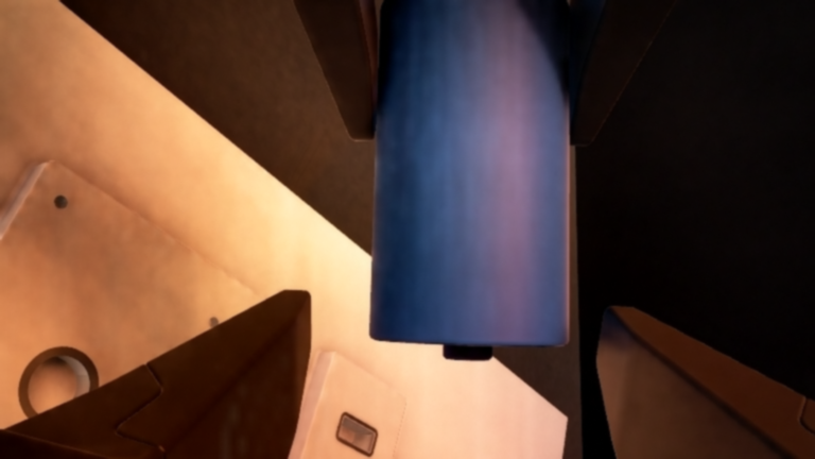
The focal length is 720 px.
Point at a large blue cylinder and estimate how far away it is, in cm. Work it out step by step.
Pixel: (457, 120)
Opposite edges: (374, 180), (568, 180)
Size in pixels = 568 - 374 = 194 px
True size ≈ 3.1 cm
Depth = focal length · true size / size in pixels = 720 · 3.1 / 194 = 11.5 cm
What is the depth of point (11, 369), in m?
0.19
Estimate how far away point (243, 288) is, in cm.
24.9
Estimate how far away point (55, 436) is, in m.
0.06
